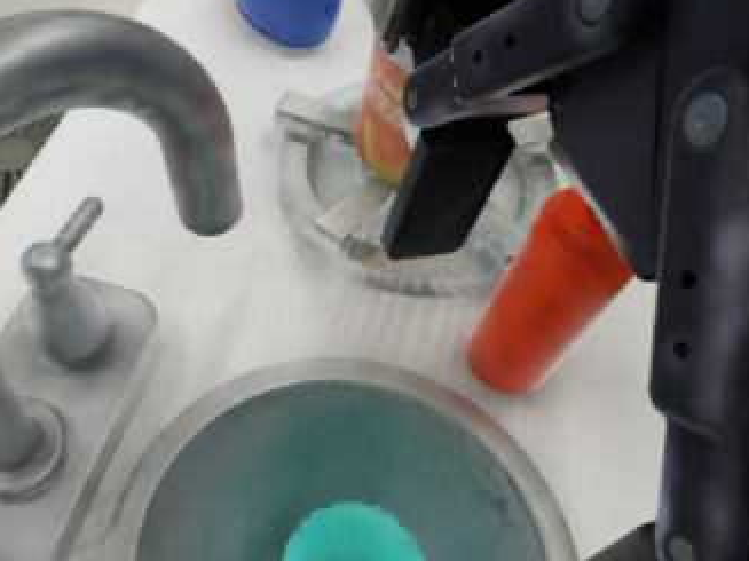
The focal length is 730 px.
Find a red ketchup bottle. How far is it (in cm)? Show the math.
Pixel: (509, 358)
Edge pixels: (493, 293), (576, 341)
Size in the image = sqrt((576 - 493)**2 + (341 - 293)**2) = 96 px
Real size ~ 3.3 cm
Depth = focal length * real size / size in the image = 730 * 3.3 / 96 = 25.1 cm
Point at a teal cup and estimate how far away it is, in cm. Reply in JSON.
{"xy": [363, 559], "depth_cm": 29.5}
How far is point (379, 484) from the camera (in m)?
0.316
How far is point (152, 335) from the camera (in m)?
0.281
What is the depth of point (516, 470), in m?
0.272
